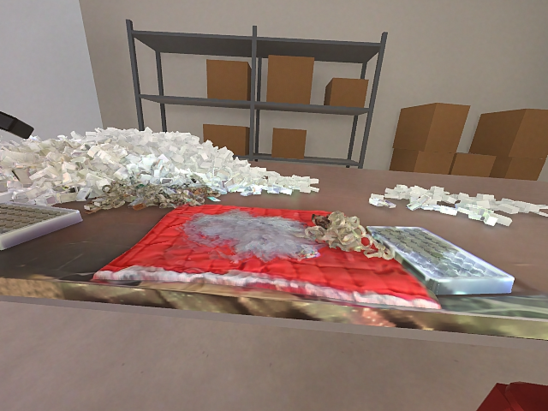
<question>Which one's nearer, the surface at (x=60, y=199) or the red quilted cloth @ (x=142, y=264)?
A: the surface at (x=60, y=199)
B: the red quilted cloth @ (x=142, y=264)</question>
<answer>B</answer>
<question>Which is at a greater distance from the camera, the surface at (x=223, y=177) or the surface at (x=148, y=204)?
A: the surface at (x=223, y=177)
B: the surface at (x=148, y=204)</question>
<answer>A</answer>
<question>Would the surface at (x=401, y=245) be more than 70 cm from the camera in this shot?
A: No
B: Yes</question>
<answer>A</answer>
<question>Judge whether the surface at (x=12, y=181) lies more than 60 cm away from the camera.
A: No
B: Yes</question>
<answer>A</answer>
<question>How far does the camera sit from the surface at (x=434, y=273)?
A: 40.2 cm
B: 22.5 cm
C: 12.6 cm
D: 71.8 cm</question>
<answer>B</answer>
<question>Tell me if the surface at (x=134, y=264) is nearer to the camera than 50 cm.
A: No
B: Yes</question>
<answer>B</answer>
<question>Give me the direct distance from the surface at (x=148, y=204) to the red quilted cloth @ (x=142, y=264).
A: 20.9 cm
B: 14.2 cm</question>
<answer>A</answer>
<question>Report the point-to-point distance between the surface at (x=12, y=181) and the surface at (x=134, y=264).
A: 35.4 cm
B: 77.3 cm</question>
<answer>A</answer>
